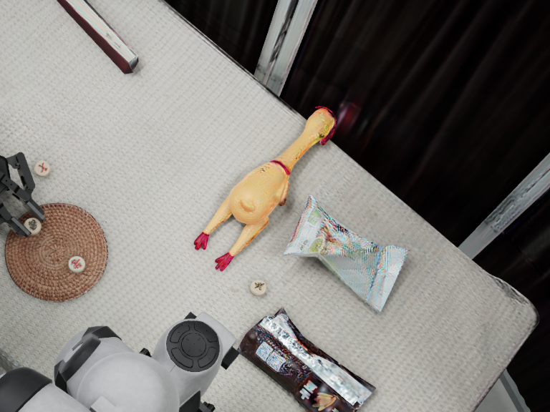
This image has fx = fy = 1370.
How much distance separates the camera from the dark brown snack bag seen at (283, 344)?
=> About 208 cm
What's the depth to the round brown woven mat seen at (36, 268)?
=> About 209 cm
I want to know how far the rubber chicken seen at (261, 183) is from the camera.
=> About 213 cm
So how far away from us is the surface at (83, 393) in this picture?
=> About 141 cm
What's the range from the camera to the surface at (250, 357)?
=> About 209 cm
Could you check if the surface at (94, 222) is closer to the camera than 400 cm?
=> Yes
